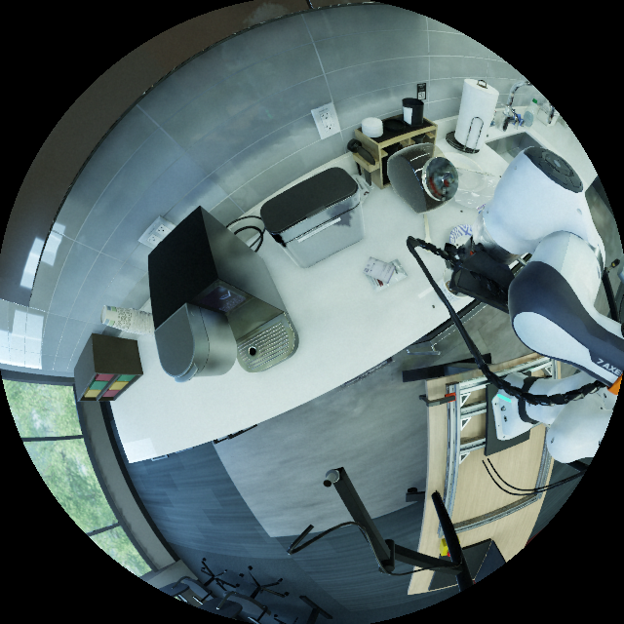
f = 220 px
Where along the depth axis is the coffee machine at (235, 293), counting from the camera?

About 41.7 cm

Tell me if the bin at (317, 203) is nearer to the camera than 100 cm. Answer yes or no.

Yes

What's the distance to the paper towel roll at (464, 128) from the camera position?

About 47.7 cm

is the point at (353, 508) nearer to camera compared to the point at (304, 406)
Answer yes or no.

Yes

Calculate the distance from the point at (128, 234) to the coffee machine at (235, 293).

About 44.6 cm

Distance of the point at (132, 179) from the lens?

About 34.3 cm

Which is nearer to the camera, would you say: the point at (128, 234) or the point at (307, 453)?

The point at (128, 234)

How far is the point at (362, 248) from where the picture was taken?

About 63.2 cm

